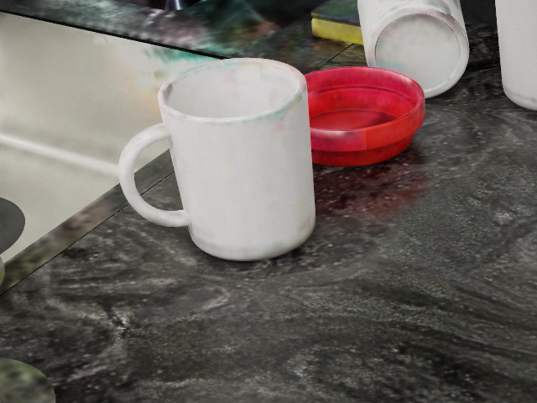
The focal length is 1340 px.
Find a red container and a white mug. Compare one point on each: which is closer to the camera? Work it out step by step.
Red container: pixel (389, 112), depth ≈ 87.2 cm
White mug: pixel (237, 144), depth ≈ 69.7 cm
Comparison: 69.7 < 87.2
Closer: white mug
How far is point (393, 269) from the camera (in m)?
0.722
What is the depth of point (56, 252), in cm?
77.1
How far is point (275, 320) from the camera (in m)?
0.692
